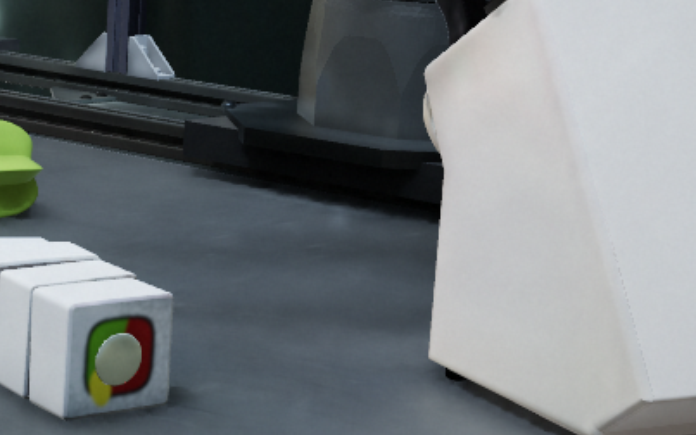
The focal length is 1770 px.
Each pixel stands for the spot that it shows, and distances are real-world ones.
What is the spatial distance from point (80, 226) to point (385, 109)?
0.19 m

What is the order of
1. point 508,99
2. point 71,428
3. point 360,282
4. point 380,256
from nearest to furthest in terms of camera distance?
1. point 71,428
2. point 508,99
3. point 360,282
4. point 380,256

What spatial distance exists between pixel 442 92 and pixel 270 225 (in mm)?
260

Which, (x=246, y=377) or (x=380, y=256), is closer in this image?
(x=246, y=377)

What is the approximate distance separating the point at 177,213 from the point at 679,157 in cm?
35.2

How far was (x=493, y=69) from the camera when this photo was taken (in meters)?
0.56

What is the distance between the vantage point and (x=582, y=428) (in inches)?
20.69

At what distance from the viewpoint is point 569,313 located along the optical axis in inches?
20.88

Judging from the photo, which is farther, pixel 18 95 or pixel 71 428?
pixel 18 95

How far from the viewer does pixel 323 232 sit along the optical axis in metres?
0.82

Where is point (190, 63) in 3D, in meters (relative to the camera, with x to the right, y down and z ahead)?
(-0.109, -0.107, 1.225)

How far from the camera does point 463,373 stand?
0.58 m

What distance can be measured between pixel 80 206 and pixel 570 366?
1.216 feet

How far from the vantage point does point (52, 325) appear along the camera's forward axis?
1.689 feet

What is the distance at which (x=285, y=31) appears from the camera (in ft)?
3.88

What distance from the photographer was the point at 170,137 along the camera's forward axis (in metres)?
1.01

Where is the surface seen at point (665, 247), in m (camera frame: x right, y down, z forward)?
(0.094, 0.009, 0.527)
